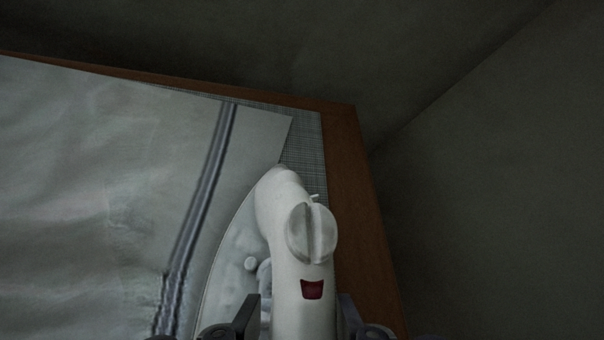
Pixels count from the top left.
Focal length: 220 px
Can you tell how far the woven mat at <303, 126> is from the camera? A rough figure will do.
Approx. 0.31 meters.
How far is the spot at <255, 261> from the woven mat at <303, 126>? A rough figure will do.
Approx. 0.20 meters.
what depth is the spot at <5, 163> at
A rough figure will do.
Approx. 0.19 meters.
Estimate, in the real 3D scene, the distance from the spot at <304, 3> to the spot at <400, 314>. A rough figure will do.
Approx. 0.38 meters.
which one closer to camera, the spot at <304, 3> or the spot at <489, 69>?
The spot at <304, 3>.
i need the depth for the spot at <255, 261>
A rough figure will do.
Approx. 0.16 meters.
The spot at <5, 163> and the spot at <479, 274>: distance? A rough figure will do.
Approx. 0.60 meters.
